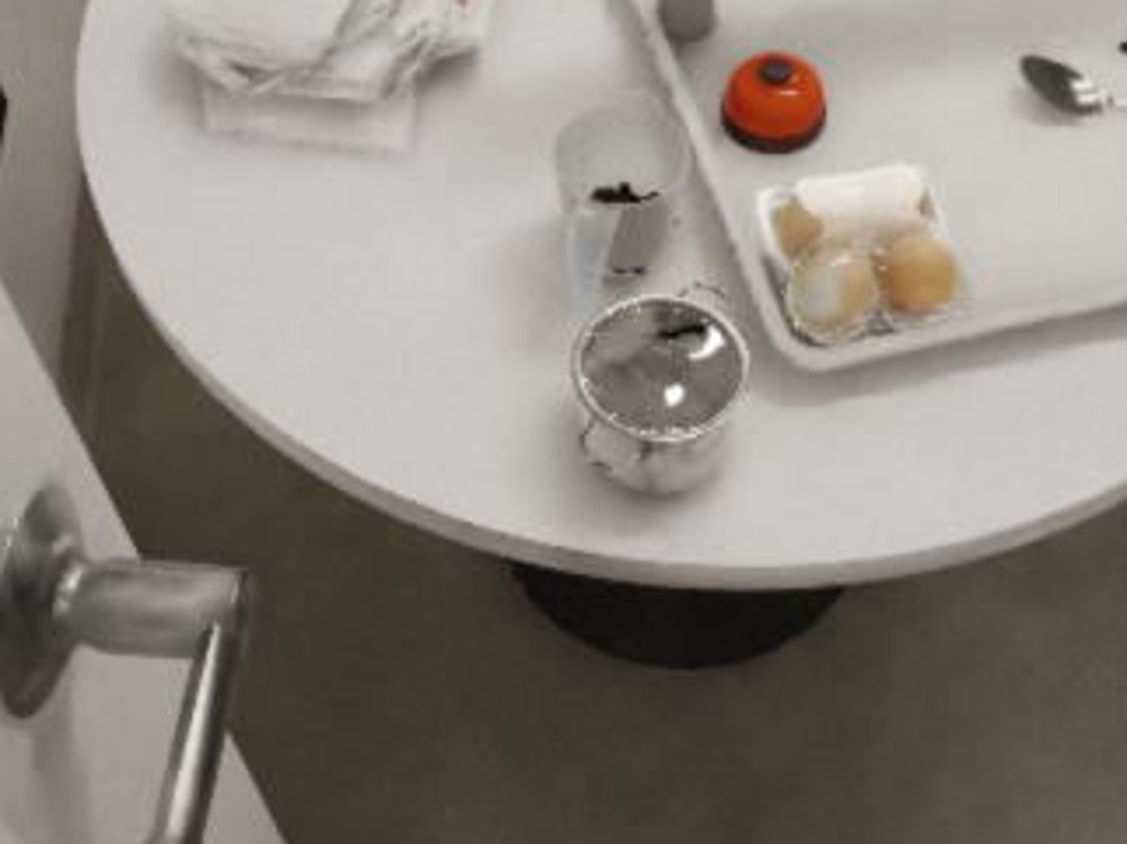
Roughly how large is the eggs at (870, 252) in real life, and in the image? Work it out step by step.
Real span ≈ 10.3 cm
Edge pixels: (773, 269), (951, 239)
Apparent span = sqrt((951 - 773)^2 + (269 - 239)^2) = 181 px
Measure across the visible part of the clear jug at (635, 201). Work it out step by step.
Real span ≈ 7.1 cm
Edge pixels: (563, 210), (681, 196)
Apparent span = sqrt((681 - 563)^2 + (210 - 196)^2) = 119 px
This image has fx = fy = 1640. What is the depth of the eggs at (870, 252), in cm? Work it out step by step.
Distance = focal length * real span / apparent span = 1640 * 10.3 / 181 = 93.3 cm
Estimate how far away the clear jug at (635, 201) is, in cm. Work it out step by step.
Distance = focal length * real span / apparent span = 1640 * 7.1 / 119 = 97.8 cm
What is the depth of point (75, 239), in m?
1.893
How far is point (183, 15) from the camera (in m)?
1.117
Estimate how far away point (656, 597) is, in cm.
165.4
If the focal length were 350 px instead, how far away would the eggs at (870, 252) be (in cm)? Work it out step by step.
Distance = focal length * real span / apparent span = 350 * 10.3 / 181 = 19.9 cm
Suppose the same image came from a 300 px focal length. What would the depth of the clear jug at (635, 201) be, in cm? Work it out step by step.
Distance = focal length * real span / apparent span = 300 * 7.1 / 119 = 17.9 cm
